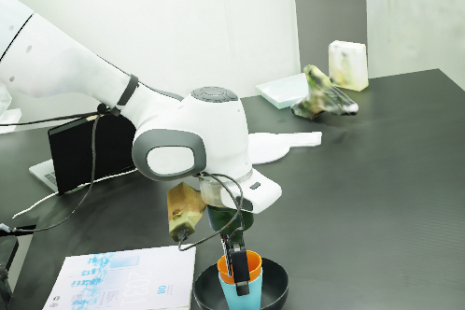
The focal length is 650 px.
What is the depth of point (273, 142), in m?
1.765
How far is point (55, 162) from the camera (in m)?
1.568
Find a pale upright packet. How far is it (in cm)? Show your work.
Position in the image: (354, 65)
Edges: (348, 42), (348, 88)
Size in the image = 88 - 42 = 46 px
Physical size ~ 14.3 cm
Distance = focal length * physical size / size in the image = 650 * 14.3 / 46 = 202.1 cm
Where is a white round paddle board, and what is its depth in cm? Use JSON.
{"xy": [260, 144], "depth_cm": 176.5}
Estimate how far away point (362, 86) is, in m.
2.020
